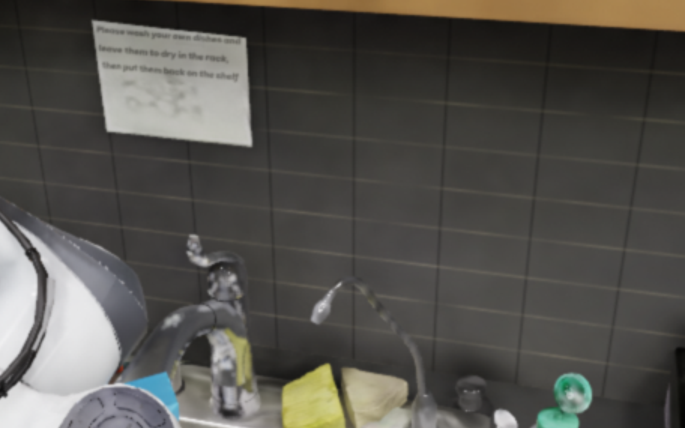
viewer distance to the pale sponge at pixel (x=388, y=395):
107.0 cm
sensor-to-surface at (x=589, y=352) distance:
110.3 cm
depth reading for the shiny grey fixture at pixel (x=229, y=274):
101.6 cm
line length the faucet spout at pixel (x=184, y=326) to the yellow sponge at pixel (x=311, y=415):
22.1 cm
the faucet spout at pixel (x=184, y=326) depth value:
88.9 cm
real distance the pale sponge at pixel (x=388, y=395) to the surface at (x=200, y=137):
35.3 cm
